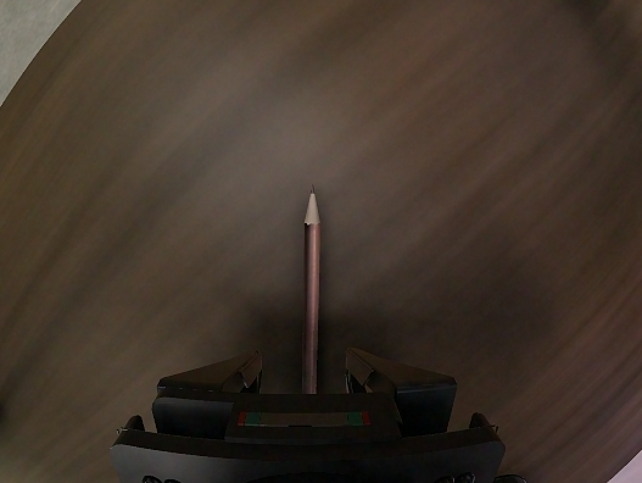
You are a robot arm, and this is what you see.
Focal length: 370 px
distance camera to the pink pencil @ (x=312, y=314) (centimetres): 18
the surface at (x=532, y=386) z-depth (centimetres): 20
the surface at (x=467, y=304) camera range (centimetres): 19
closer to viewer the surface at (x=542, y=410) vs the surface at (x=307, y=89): surface at (x=307, y=89)
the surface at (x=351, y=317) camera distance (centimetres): 19
